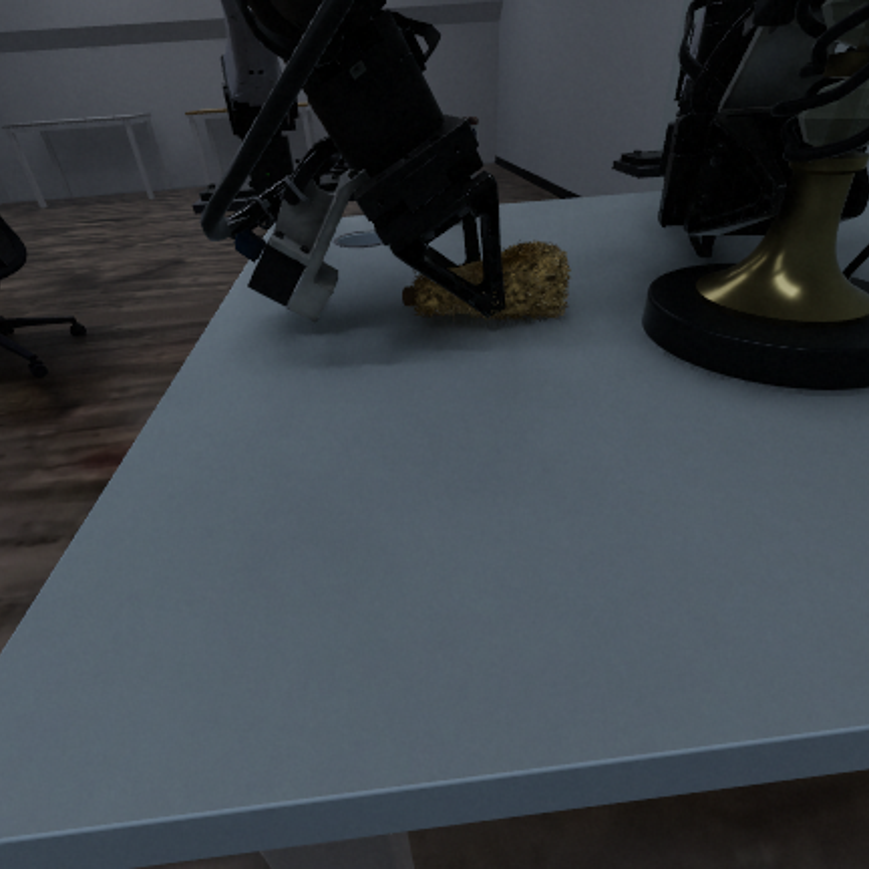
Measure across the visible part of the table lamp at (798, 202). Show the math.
Actual size ≈ 16.7 cm
Opposite edges: (784, 388), (814, 16)
Size in pixels = √((814 − 784)² + (388 − 16)²) = 373 px
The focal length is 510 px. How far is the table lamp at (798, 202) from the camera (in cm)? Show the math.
Distance from the camera = focal length × actual size / size in pixels = 510 × 16.7 / 373 = 22.8 cm
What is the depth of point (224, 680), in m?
0.136
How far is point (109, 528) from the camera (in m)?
0.188
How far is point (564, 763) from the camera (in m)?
0.115
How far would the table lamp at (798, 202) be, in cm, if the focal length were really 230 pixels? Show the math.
Distance from the camera = focal length × actual size / size in pixels = 230 × 16.7 / 373 = 10.3 cm
